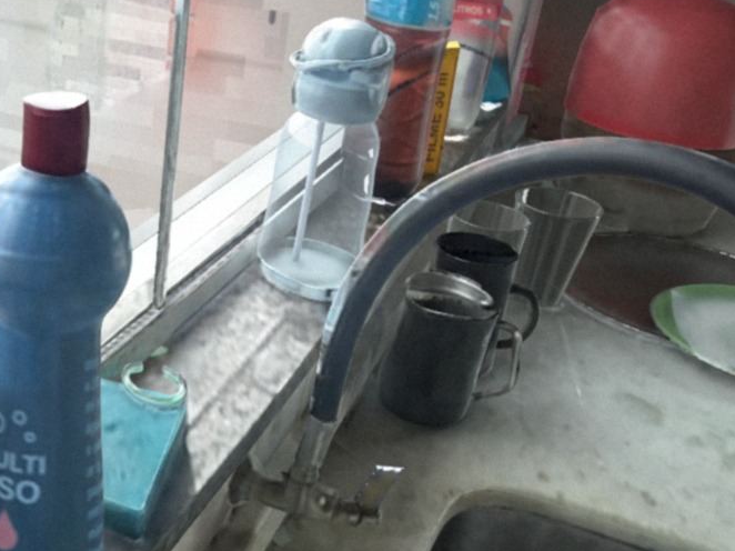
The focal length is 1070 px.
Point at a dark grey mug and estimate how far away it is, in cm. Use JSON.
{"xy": [447, 369], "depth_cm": 96.6}
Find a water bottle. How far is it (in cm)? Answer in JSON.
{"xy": [336, 60], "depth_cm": 78.4}
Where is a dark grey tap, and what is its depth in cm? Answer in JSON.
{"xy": [717, 182], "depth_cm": 48.2}
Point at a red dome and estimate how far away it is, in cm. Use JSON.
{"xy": [706, 87], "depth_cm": 139.7}
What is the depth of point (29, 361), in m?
0.433
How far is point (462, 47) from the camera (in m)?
1.251
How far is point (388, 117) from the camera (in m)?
1.034
